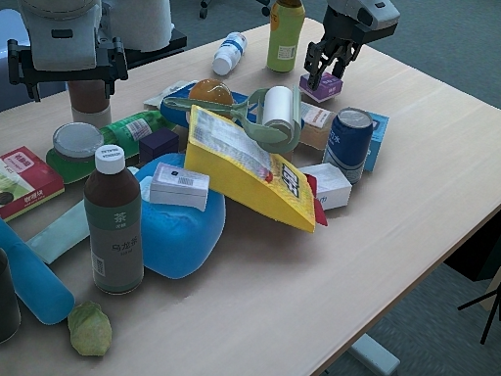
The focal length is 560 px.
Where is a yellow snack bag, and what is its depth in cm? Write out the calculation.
Position in the image: (237, 173)
Endpoints: (188, 133), (327, 226)
Span in the image = √((327 - 188)² + (226 - 133)²) = 167 px
Real span ≈ 22.8 cm
Distance from the camera = focal length · real span / span in the image = 560 · 22.8 / 167 = 76.5 cm
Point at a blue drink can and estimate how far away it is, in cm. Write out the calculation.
Position in the image: (349, 157)
Endpoints: (340, 171), (357, 108)
Span in the image = √((357 - 340)² + (171 - 108)²) = 65 px
Real span ≈ 10.2 cm
Distance from the camera = focal length · real span / span in the image = 560 · 10.2 / 65 = 87.9 cm
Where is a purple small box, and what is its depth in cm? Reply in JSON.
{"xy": [333, 85], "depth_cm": 109.0}
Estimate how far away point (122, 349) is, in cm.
64.9
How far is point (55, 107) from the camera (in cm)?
101.0
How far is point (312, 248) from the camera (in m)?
0.80
